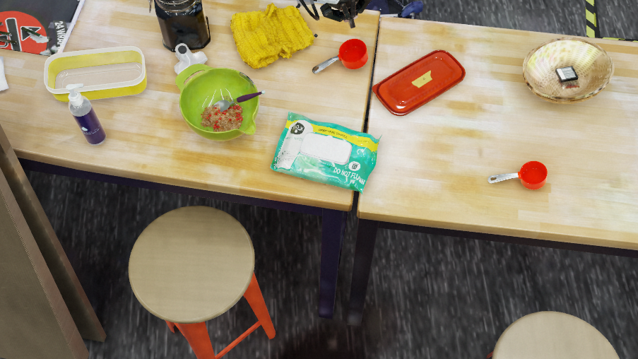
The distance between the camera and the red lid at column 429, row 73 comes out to 5.7 ft.
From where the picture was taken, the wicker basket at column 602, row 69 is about 5.5 ft away.
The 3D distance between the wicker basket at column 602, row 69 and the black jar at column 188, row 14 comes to 3.4 ft.
